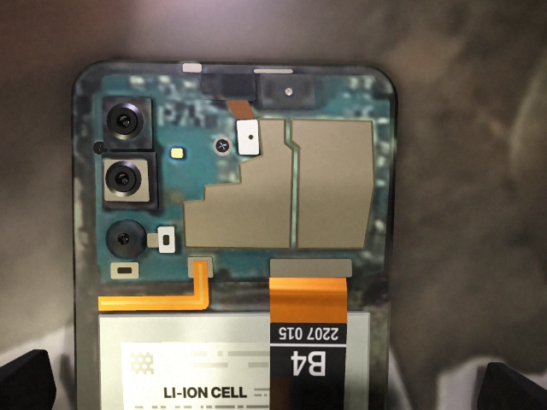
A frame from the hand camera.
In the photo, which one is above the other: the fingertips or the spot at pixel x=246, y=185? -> In the photo, the spot at pixel x=246, y=185 is above the fingertips.
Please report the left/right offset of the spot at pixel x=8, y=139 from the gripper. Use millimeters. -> From here, 61 mm to the left.
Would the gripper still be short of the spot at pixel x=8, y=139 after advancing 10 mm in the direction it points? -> Yes
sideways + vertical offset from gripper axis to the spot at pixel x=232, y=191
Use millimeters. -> The gripper should go 8 mm to the left and 40 mm up.
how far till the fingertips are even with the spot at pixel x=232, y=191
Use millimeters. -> 15 mm ahead.
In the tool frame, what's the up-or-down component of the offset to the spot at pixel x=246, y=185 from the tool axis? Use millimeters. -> Shift 41 mm up to line up.
